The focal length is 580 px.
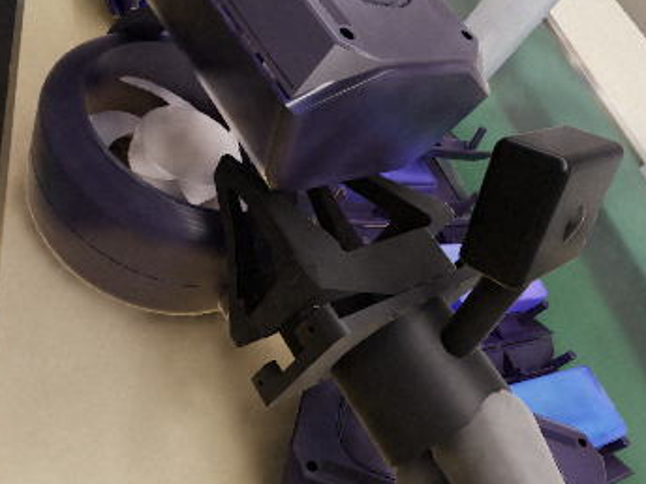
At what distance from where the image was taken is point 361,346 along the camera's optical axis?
0.722 ft

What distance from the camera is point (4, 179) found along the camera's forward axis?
1.043 feet

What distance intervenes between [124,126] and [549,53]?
0.79 meters

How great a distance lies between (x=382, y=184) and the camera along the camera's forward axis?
0.27 metres

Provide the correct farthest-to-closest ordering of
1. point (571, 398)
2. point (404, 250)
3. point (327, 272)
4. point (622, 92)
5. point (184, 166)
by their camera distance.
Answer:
1. point (622, 92)
2. point (571, 398)
3. point (184, 166)
4. point (404, 250)
5. point (327, 272)

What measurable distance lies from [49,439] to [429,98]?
21.6 centimetres

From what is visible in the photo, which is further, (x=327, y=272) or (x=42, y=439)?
(x=42, y=439)

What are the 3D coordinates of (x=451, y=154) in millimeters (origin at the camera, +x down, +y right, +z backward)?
(-68, 100, -477)

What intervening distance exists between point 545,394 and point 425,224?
20.0cm

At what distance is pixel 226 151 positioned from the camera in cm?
32.9

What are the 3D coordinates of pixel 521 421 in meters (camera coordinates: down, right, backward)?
(0.063, 0.069, -0.206)

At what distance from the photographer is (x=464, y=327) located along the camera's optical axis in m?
0.21

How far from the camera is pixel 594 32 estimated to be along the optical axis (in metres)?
1.12

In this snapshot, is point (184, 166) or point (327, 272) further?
point (184, 166)

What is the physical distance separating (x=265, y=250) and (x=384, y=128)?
3.67 inches

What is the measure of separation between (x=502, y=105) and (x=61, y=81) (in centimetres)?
56.3

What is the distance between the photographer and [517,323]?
18.63 inches

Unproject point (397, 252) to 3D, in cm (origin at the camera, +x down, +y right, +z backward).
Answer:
(0.5, 2.8, -23.0)

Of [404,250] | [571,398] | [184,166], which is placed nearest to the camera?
[404,250]

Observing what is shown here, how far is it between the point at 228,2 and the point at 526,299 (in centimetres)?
33.8

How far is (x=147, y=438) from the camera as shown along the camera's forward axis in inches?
10.70

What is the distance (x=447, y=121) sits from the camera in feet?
0.81
